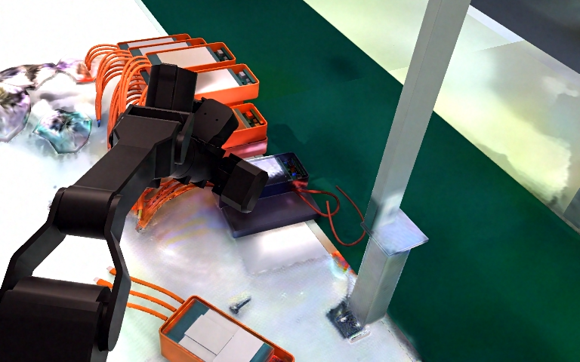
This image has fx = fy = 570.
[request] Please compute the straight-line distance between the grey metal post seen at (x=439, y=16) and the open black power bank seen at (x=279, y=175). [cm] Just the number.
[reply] 46.0
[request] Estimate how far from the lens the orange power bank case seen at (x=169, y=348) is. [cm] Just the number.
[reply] 65.3
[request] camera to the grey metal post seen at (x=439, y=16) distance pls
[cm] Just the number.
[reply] 48.1
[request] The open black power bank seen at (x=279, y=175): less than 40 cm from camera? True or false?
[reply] False
